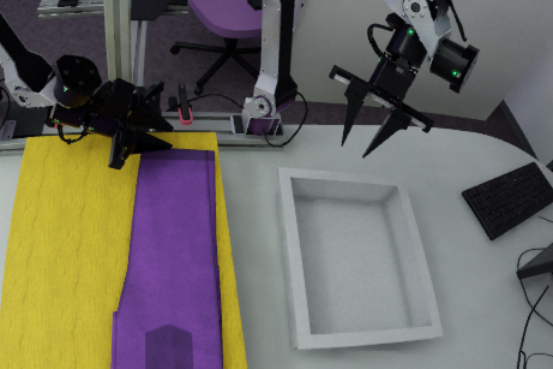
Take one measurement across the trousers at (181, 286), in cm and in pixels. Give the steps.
Physical size ≈ 14.4 cm
Endpoints: (122, 286), (220, 286)
Apparent size = 220 - 122 = 98 px
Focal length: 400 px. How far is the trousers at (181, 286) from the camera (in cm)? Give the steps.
Distance from the camera = focal length * physical size / apparent size = 400 * 14.4 / 98 = 58.8 cm
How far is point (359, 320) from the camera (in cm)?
70.9
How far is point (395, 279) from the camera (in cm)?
76.6
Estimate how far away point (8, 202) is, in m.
0.707
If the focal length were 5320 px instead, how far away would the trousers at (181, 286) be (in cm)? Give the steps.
Distance from the camera = focal length * physical size / apparent size = 5320 * 14.4 / 98 = 781.7 cm
